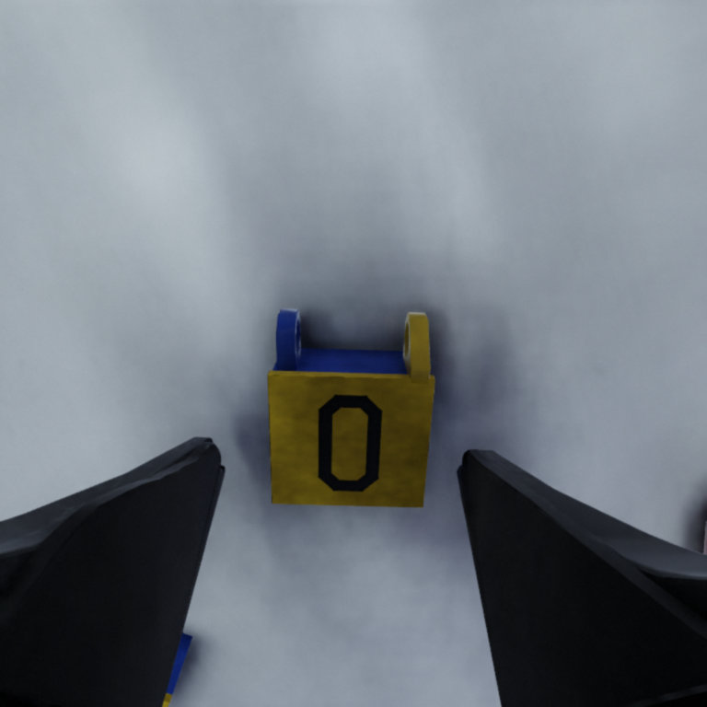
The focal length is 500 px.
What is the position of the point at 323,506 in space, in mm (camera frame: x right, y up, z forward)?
(-10, -53, 173)

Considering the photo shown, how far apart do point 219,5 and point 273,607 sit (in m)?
0.19

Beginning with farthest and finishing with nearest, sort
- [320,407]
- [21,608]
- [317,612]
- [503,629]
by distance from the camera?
[317,612] → [320,407] → [503,629] → [21,608]

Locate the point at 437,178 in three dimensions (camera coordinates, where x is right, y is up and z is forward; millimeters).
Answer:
(23, 48, 135)

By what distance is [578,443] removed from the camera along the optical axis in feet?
0.54

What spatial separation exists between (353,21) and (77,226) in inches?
3.62

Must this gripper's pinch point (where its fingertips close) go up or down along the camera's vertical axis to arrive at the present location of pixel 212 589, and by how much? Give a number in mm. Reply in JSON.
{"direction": "down", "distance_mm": 65}

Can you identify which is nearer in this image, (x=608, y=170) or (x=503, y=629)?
(x=503, y=629)

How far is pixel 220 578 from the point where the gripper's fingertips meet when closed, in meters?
0.09

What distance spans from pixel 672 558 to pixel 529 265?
91 millimetres

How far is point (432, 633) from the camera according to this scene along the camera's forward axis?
7.65 inches

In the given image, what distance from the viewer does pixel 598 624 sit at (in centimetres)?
6.9

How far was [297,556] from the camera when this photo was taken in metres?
0.18

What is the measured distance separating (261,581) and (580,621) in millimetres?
138

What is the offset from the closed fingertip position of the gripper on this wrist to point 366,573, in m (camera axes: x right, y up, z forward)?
(0.008, -0.057, 0.043)

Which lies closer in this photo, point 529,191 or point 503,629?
point 503,629

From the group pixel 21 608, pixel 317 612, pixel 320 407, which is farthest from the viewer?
pixel 317 612

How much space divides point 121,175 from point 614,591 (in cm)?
14.4

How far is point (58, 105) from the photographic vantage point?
12.9 cm

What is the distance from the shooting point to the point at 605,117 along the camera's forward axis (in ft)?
0.43

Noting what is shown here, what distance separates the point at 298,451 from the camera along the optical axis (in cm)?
13.5

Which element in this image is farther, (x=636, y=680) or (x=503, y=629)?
(x=503, y=629)

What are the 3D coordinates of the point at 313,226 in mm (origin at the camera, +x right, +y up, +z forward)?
(-11, 36, 140)

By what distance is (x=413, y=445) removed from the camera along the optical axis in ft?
0.44

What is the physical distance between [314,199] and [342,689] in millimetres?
194

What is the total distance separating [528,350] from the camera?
153 millimetres

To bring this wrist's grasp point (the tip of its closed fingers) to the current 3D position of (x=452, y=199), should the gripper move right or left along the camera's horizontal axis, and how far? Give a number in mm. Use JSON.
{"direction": "right", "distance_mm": 31}
